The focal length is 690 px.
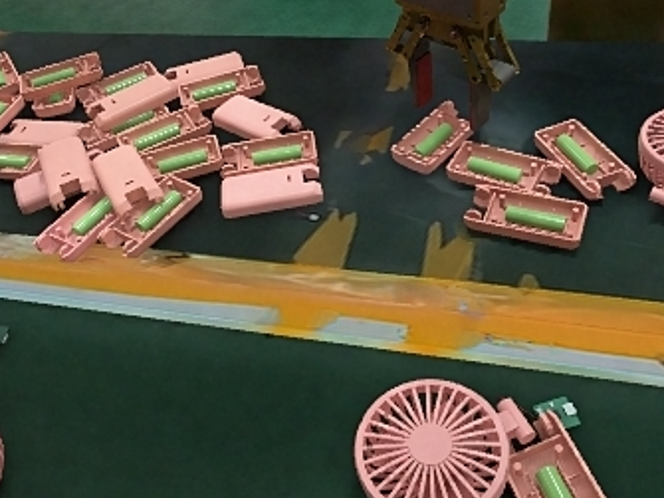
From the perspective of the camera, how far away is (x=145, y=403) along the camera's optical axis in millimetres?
523

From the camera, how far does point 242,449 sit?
0.49 meters

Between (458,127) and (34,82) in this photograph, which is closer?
(458,127)

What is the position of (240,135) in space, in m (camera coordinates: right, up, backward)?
(-0.098, 0.122, -0.732)

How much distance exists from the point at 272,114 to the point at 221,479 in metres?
0.39

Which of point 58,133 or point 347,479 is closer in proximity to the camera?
point 347,479

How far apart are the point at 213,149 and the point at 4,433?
32.9cm

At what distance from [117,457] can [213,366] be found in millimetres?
91

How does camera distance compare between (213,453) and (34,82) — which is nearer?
(213,453)

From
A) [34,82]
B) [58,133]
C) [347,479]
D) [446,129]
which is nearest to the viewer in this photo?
[347,479]

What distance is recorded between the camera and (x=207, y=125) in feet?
2.39

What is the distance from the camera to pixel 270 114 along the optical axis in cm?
72.6

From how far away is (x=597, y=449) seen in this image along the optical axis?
454 millimetres

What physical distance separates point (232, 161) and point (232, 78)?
0.15 m

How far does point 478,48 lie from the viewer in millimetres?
576

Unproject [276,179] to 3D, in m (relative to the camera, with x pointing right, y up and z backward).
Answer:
(-0.053, 0.067, -0.652)

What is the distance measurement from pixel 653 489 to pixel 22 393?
451mm

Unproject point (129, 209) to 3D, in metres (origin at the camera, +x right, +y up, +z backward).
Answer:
(-0.186, 0.037, -0.634)

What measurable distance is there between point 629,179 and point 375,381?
0.29m

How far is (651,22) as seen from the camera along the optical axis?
79.5 centimetres

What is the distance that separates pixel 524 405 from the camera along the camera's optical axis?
48.1 centimetres

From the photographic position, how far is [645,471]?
0.44 m

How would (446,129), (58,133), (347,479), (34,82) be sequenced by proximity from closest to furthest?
1. (347,479)
2. (446,129)
3. (58,133)
4. (34,82)
